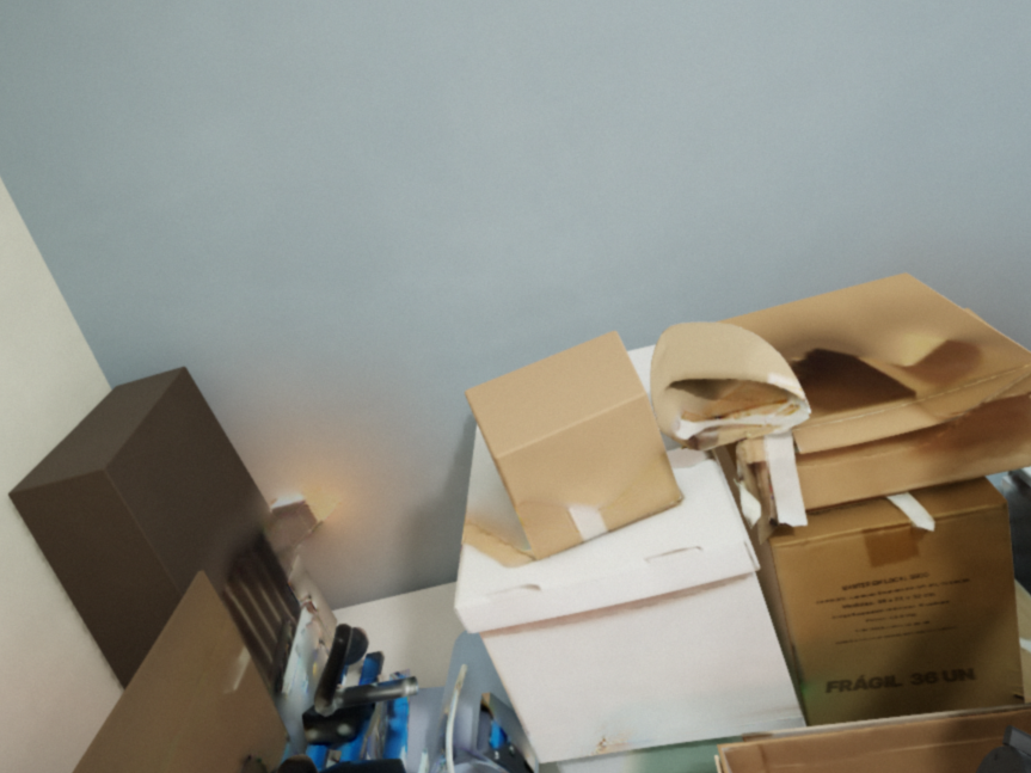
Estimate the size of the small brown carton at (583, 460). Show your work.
Real size: about 18.7 cm
Edges: (541, 359), (612, 528)
Size in the image = sqrt((612 - 541)^2 + (528 - 359)^2) = 183 px
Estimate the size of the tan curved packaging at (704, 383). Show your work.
Real size: about 13.0 cm
Edges: (651, 397), (786, 362)
Size in the image = sqrt((786 - 651)^2 + (397 - 362)^2) = 139 px
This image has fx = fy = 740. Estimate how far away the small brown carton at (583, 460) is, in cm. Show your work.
Distance = focal length * real size / size in the image = 740 * 18.7 / 183 = 75.6 cm
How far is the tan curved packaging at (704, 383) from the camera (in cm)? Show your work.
Distance = focal length * real size / size in the image = 740 * 13.0 / 139 = 69.2 cm
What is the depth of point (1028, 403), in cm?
69.5
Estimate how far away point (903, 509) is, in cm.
72.4
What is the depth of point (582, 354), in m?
0.799
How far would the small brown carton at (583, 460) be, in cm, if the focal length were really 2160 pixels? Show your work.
Distance = focal length * real size / size in the image = 2160 * 18.7 / 183 = 220.7 cm
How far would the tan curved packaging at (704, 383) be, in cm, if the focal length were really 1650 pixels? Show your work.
Distance = focal length * real size / size in the image = 1650 * 13.0 / 139 = 154.3 cm
